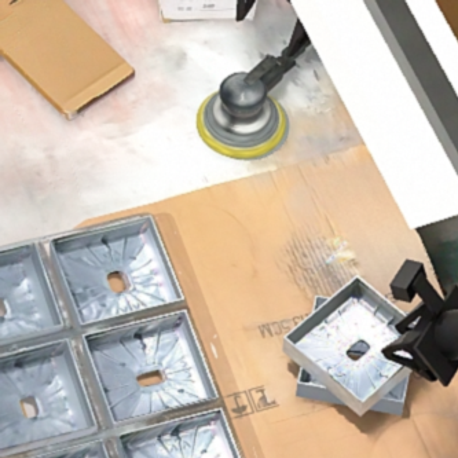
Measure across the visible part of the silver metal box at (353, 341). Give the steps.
Actual size: about 13.7 cm
Opposite edges: (319, 307), (396, 384)
Size in pixels = sqrt((396 - 319)^2 + (384 - 307)^2) = 109 px
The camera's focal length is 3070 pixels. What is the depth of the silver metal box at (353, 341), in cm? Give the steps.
Depth = focal length * actual size / size in pixels = 3070 * 13.7 / 109 = 385.9 cm
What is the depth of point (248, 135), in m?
3.915
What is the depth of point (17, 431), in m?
3.655
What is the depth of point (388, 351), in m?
3.592
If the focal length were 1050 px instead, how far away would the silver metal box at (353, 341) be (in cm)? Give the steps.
Depth = focal length * actual size / size in pixels = 1050 * 13.7 / 109 = 132.0 cm
